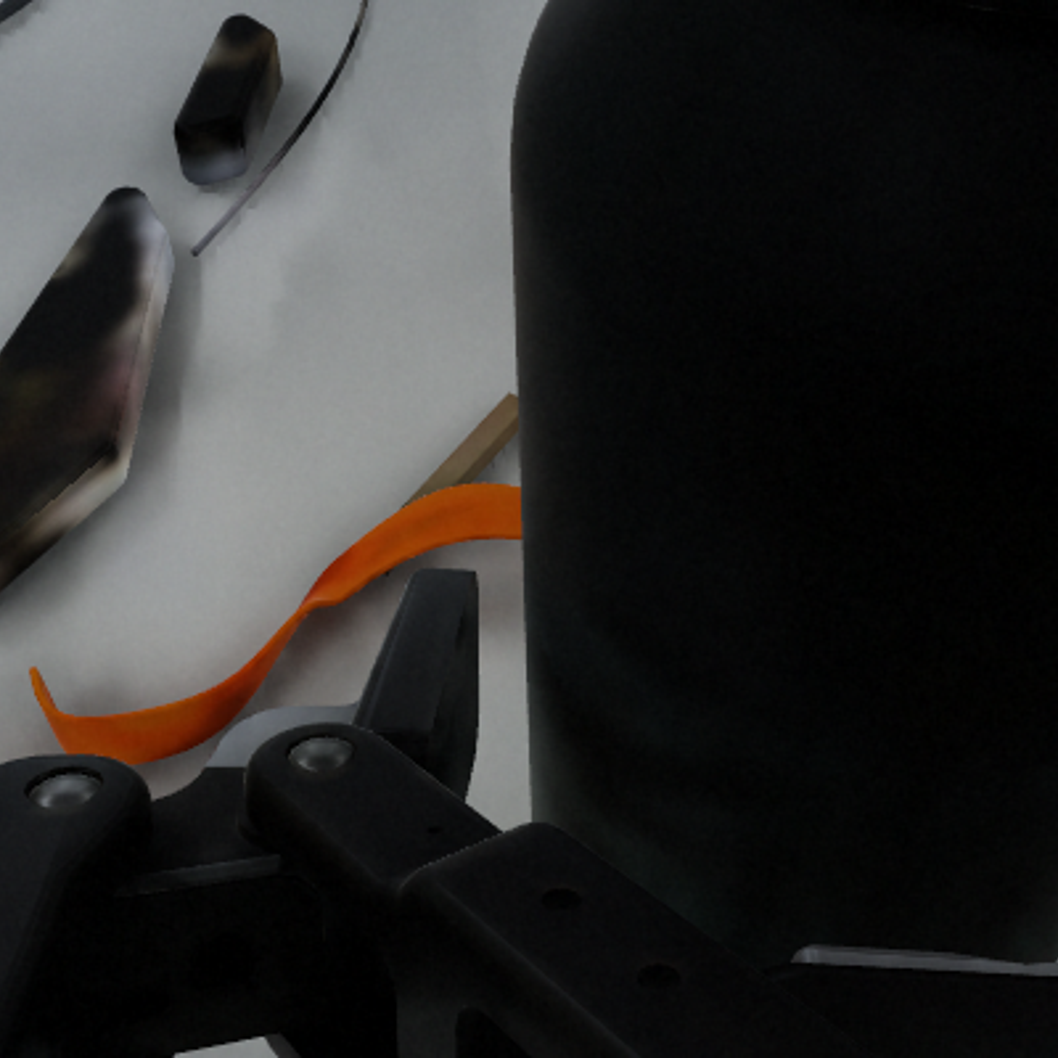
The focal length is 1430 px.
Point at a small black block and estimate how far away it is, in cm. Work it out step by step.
Location: (242, 70)
Endpoints: (193, 86), (266, 121)
Apparent span = sqrt((266 - 193)**2 + (121 - 86)**2) = 81 px
True span ~ 2.5 cm
Distance = focal length * true span / apparent span = 1430 * 2.5 / 81 = 44.1 cm
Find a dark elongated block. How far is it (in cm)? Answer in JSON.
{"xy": [6, 490], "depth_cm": 33.3}
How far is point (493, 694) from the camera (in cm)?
31.4
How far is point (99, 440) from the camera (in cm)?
34.4
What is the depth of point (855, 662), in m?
0.112
